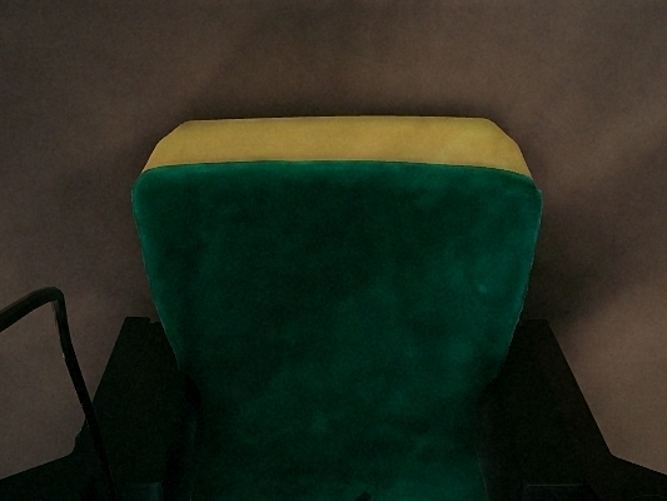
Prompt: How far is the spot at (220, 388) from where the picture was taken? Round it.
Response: Looks like 14 cm.

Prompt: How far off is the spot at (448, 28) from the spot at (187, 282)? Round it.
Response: I get 7 cm.

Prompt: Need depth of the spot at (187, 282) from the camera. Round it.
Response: 13 cm from the camera.

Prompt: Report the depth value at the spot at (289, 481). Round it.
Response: The camera is 15 cm from the spot at (289, 481).

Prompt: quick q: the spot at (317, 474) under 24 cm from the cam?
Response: Yes

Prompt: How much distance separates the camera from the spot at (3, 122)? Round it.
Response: 15 cm, roughly.

